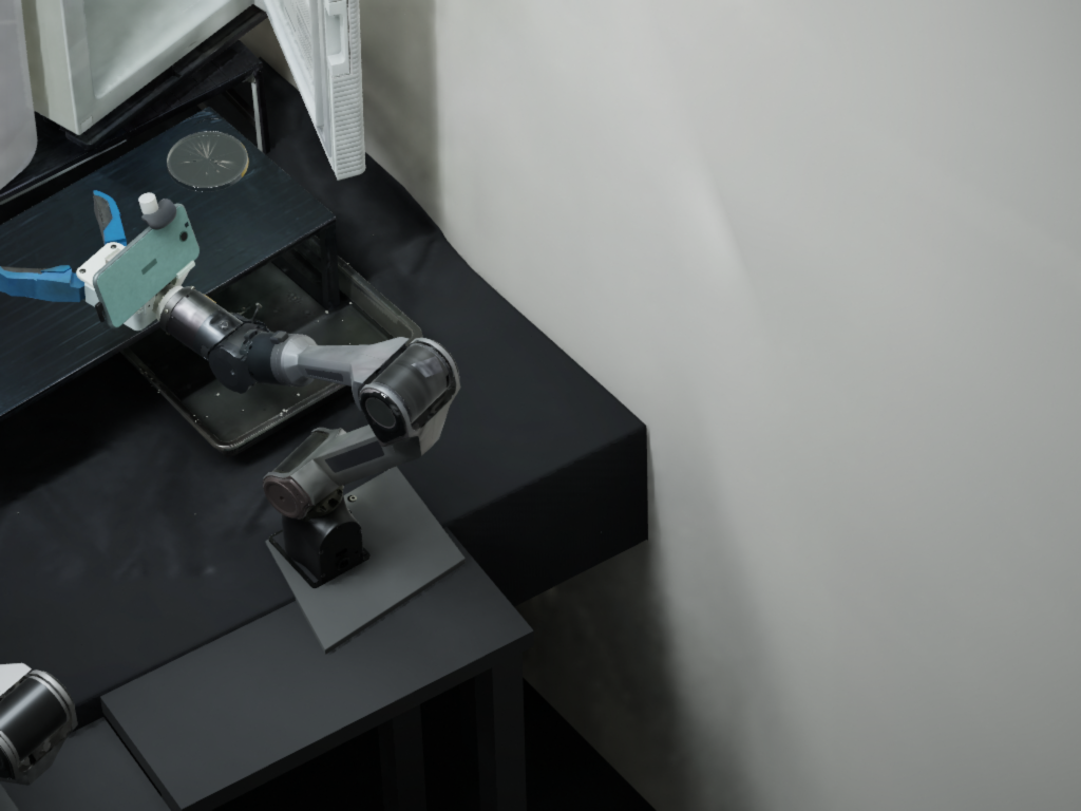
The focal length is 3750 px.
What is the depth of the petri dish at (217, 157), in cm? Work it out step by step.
True size ≈ 9.8 cm
Opposite edges: (166, 161), (248, 161)
Size in pixels = 248 - 166 = 82 px
Distance from the camera = focal length · true size / size in pixels = 3750 · 9.8 / 82 = 448.2 cm
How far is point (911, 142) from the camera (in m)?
3.637
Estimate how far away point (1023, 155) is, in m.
3.490
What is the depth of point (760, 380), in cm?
411.9
